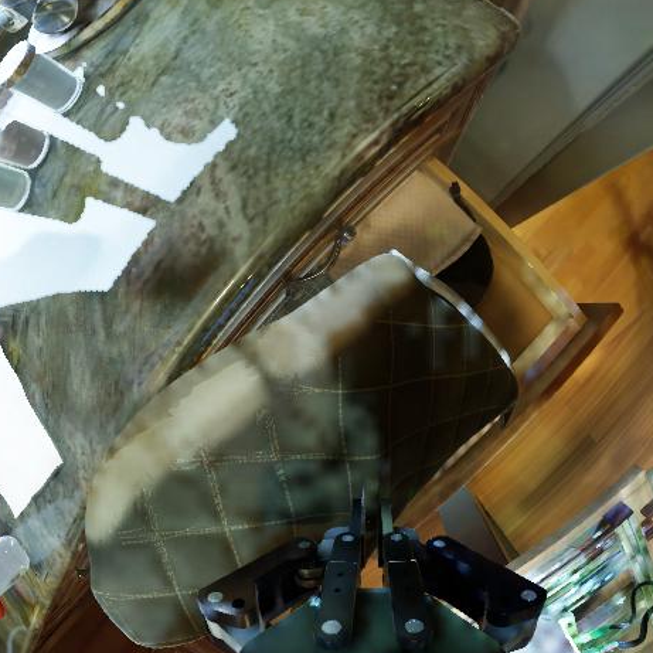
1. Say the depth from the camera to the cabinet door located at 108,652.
68.3 centimetres
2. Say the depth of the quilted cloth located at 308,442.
18.7 centimetres
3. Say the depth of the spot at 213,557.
16.2 centimetres
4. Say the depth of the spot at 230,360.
18.9 centimetres
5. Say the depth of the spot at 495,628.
8.7 centimetres
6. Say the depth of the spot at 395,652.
7.8 centimetres
